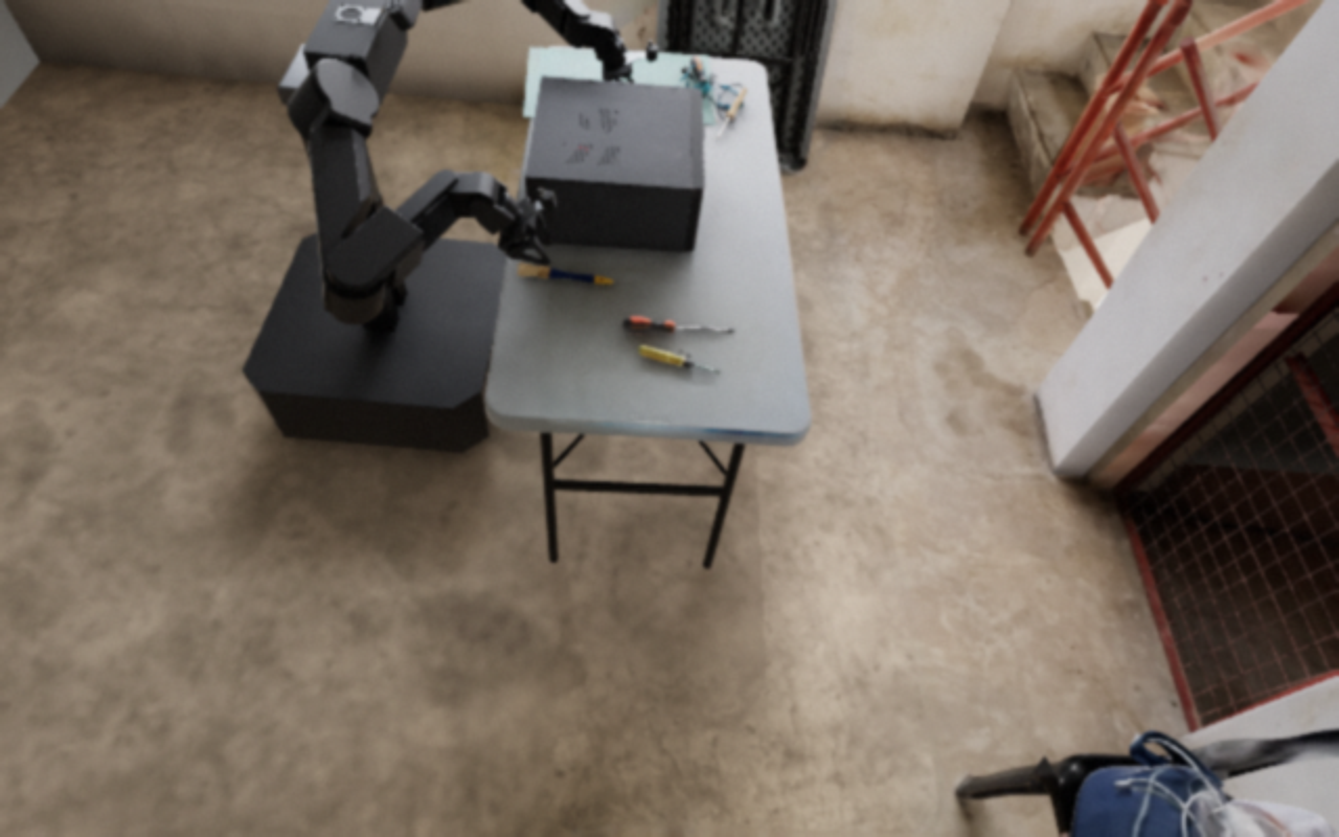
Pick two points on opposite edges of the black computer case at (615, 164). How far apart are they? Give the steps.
Actual span ≈ 35.8 cm
Endpoints: (527, 158), (704, 171)
Span in the image = √((704 − 527)² + (171 − 158)²) = 177 px
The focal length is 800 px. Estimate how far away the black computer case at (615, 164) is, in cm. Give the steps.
Depth = focal length × actual span ÷ span in the image = 800 × 35.8 ÷ 177 = 161.8 cm
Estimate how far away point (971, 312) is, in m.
2.710
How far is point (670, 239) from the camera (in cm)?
170.0
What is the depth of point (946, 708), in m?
1.929
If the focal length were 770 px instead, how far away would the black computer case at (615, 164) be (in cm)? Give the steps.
Depth = focal length × actual span ÷ span in the image = 770 × 35.8 ÷ 177 = 155.7 cm
